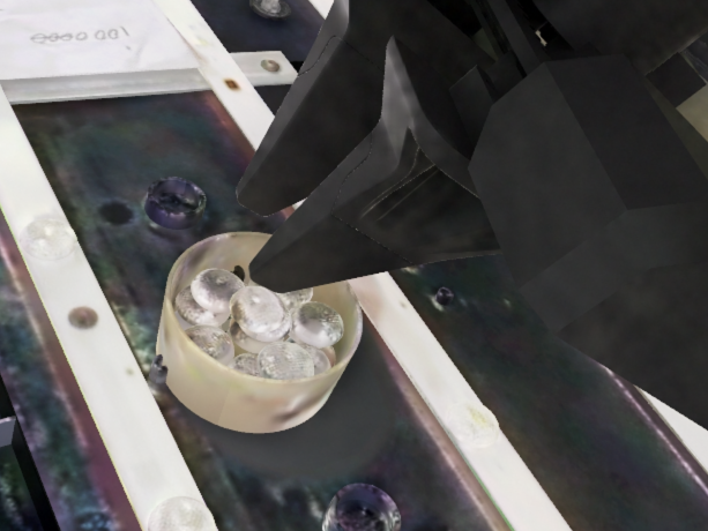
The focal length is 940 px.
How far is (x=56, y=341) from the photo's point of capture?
0.256 meters

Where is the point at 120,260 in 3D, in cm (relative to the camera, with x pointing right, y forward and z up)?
(-7.0, 28.3, 0.2)

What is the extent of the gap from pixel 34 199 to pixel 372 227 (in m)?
0.125

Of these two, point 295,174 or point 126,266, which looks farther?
point 126,266

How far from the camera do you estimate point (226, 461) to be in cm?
24.6

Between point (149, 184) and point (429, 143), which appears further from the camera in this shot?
point (149, 184)

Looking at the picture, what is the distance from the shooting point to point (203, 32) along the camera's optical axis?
1.229ft

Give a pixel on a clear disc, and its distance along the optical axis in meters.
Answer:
(311, 321), 0.262 meters

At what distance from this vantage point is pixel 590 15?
17.3 centimetres

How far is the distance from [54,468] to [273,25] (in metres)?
0.234

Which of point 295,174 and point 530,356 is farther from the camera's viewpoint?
point 530,356

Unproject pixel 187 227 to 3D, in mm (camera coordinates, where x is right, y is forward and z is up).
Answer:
(-53, 301, 12)

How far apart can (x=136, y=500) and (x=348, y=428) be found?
0.214ft

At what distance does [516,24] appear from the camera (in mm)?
173

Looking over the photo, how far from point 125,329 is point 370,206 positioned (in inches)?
3.98

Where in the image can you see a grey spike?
(265, 8)

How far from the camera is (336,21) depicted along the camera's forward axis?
224 mm

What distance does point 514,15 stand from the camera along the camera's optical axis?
0.175 meters

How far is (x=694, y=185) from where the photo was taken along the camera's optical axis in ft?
0.410
